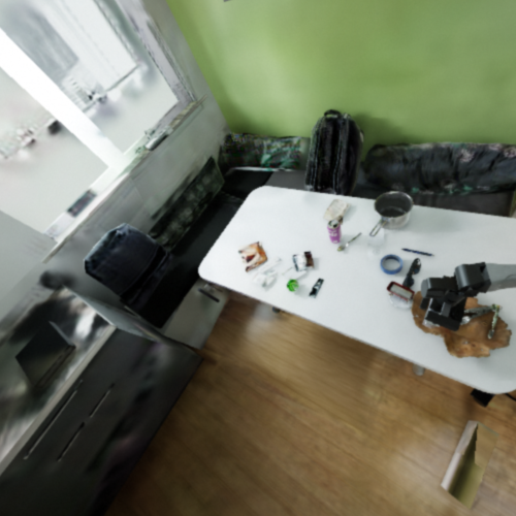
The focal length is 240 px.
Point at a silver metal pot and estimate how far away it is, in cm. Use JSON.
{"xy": [387, 207], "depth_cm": 126.3}
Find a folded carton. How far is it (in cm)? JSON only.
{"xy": [464, 484], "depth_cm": 109.9}
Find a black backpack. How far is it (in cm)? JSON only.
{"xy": [325, 157], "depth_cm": 151.6}
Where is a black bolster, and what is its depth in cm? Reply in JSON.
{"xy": [468, 167], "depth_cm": 133.2}
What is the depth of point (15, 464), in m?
1.06
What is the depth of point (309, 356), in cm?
173.3
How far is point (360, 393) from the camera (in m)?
1.52
